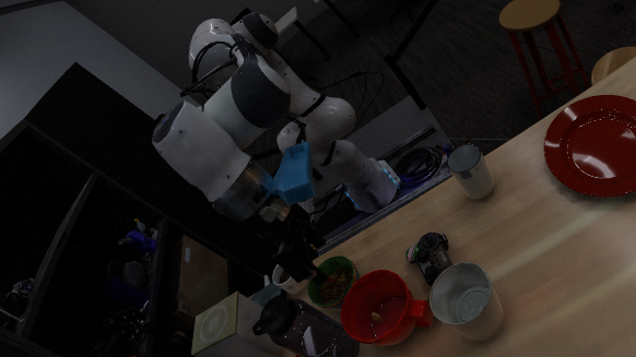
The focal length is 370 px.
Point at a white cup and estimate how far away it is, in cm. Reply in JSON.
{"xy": [466, 276], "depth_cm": 54.0}
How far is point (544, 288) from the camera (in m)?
0.50
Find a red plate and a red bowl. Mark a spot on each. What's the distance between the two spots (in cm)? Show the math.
Red plate: pixel (598, 127), depth ≈ 53.1 cm
Red bowl: pixel (378, 292), depth ≈ 71.2 cm
Offset across the image ≈ 54.1 cm
Depth offset = 71.2 − 53.1 = 18.1 cm
Straight-line distance = √(offset across the image² + depth offset²) = √(54.1² + 18.1²) = 57.0 cm
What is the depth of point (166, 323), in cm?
136.1
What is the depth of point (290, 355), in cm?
82.7
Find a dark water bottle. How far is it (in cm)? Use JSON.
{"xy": [324, 340], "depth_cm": 63.1}
